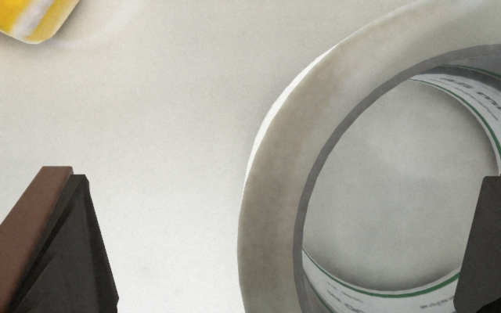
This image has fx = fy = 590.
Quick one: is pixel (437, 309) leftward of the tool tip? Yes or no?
No.

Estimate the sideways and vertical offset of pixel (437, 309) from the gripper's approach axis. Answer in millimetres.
56 millimetres to the right; 85 millimetres down.

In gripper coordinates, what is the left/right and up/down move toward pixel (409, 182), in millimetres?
53 millimetres to the right; 61 millimetres down.

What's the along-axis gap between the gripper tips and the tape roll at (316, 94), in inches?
Roughly 1.4 inches.

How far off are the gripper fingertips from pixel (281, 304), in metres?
Roughly 0.036 metres.

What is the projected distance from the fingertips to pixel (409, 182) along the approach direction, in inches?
Roughly 4.2 inches.

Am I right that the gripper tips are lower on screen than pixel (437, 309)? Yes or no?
No.

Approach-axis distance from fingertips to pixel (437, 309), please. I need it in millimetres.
Roughly 69 millimetres.

